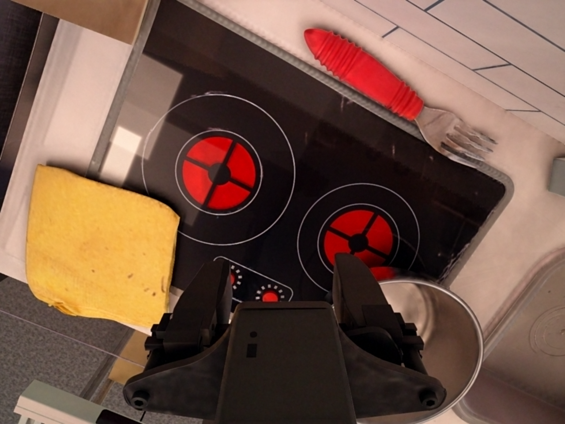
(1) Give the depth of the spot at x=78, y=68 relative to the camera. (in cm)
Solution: 24.4 centimetres
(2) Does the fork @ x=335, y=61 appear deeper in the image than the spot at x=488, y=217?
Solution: no
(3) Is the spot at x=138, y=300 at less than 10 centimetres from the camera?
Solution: no
